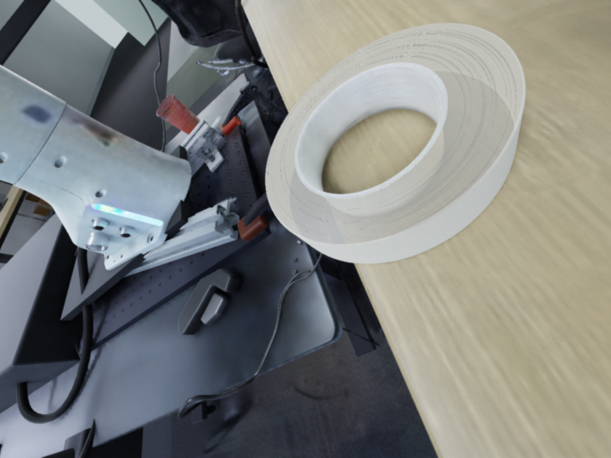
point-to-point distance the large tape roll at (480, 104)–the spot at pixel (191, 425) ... 164 centimetres.
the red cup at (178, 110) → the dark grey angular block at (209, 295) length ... 37 centimetres.
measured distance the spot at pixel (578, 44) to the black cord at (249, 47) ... 45 centimetres.
